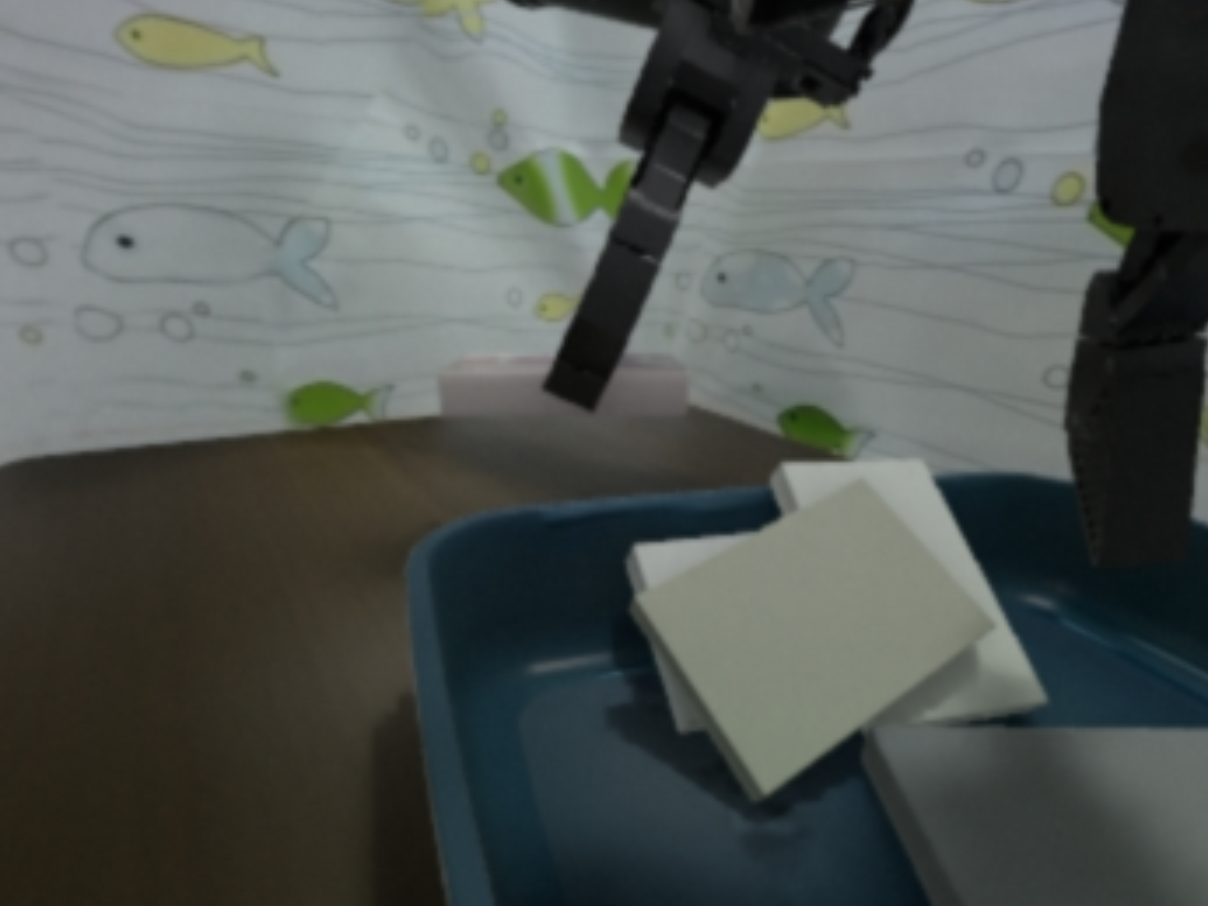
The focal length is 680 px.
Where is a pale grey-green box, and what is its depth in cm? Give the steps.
Location: (754, 631)
Opposite edges: (753, 532), (875, 714)
Apparent size = √((875 - 753)² + (714 - 532)²) = 219 px
True size ≈ 7.6 cm
Depth = focal length × true size / apparent size = 680 × 7.6 / 219 = 23.6 cm
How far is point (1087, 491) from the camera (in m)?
0.231
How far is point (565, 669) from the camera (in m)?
0.280
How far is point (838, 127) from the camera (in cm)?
53.3
